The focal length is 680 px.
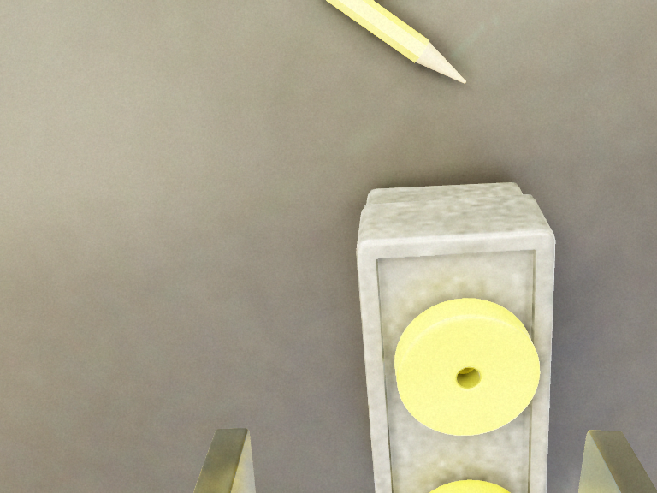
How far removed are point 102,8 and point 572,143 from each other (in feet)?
0.489

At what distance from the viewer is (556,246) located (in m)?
0.224

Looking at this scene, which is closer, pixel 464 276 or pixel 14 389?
pixel 464 276

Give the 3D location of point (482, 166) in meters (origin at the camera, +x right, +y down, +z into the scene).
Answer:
(0.050, -0.026, 0.216)

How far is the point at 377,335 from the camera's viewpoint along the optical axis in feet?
0.578

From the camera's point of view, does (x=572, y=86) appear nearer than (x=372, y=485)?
Yes

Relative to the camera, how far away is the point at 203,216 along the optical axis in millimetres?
229

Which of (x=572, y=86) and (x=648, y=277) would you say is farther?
(x=648, y=277)

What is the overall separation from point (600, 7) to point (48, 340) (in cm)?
21.4

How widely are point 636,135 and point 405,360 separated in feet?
0.355

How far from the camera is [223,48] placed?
8.20 inches

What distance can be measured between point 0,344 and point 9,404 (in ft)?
0.083

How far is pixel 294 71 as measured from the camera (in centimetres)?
20.9

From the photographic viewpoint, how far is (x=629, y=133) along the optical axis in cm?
20.9

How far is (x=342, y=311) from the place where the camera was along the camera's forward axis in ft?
0.782

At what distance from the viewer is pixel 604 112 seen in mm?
207

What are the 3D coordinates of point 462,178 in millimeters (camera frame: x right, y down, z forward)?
(43, -22, 218)
